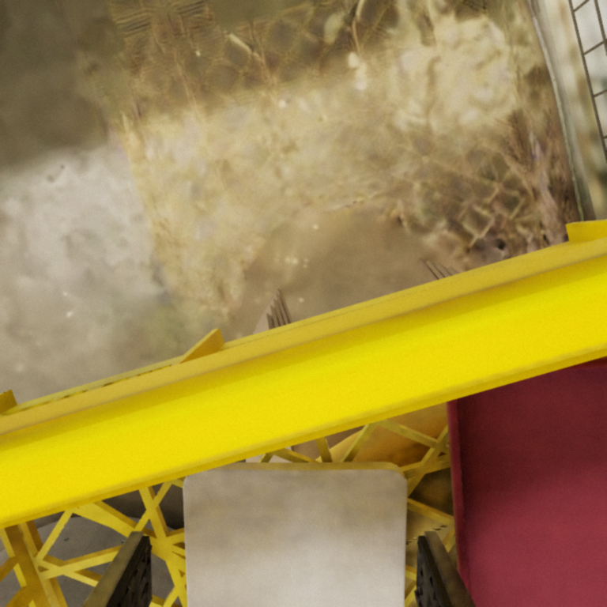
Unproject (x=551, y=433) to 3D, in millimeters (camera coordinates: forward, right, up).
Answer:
(182, 81, -43)

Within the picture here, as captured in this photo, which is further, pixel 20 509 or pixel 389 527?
pixel 389 527

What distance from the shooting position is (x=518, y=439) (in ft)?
0.60

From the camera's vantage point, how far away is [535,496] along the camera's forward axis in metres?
0.18

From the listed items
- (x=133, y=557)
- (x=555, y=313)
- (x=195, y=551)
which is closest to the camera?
(x=555, y=313)

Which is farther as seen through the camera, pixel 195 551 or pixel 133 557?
pixel 195 551

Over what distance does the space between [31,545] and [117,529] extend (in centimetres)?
3.1

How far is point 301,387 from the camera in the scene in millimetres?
72

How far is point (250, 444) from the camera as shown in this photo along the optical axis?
0.07 metres

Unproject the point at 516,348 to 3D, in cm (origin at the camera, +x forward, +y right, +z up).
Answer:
(7.2, 2.7, -0.6)

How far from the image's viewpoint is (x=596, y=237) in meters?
0.16

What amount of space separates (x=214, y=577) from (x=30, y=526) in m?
0.07

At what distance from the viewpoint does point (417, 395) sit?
0.238 ft

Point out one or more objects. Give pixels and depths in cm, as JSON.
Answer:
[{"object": "wire display rack", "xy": [597, 95], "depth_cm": 72.1}, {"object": "yellow plastic crate", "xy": [144, 450], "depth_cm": 7.4}]

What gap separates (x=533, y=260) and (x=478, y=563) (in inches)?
5.67

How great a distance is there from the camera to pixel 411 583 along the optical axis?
0.20 meters

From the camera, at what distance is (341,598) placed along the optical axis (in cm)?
18.6

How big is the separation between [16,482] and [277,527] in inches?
4.82
